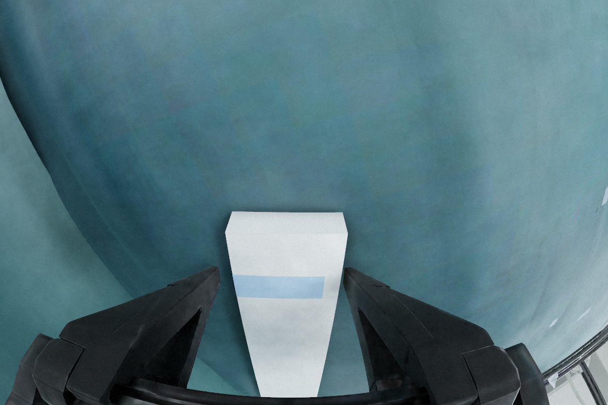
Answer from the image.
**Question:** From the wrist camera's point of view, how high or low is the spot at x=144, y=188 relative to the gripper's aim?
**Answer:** 0.032 meters up

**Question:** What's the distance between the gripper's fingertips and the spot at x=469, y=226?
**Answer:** about 0.106 meters

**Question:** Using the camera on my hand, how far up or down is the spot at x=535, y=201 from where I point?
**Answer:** 0.022 meters up

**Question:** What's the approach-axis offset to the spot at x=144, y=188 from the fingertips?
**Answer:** about 0.011 meters

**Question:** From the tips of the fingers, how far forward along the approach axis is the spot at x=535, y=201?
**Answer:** about 0.009 meters

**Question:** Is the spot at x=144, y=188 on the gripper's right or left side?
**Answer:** left

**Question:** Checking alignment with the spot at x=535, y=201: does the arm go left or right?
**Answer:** right

